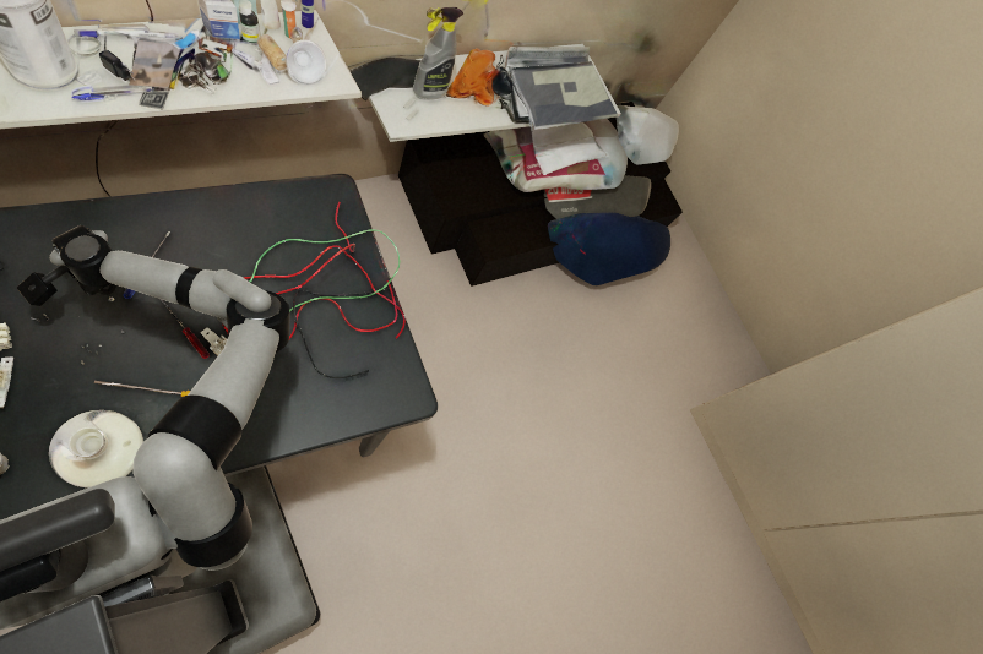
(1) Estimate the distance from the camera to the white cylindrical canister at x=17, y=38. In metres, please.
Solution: 1.08 meters
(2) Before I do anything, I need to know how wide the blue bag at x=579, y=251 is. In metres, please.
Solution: 0.27 meters
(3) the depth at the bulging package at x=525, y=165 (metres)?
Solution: 2.05 meters
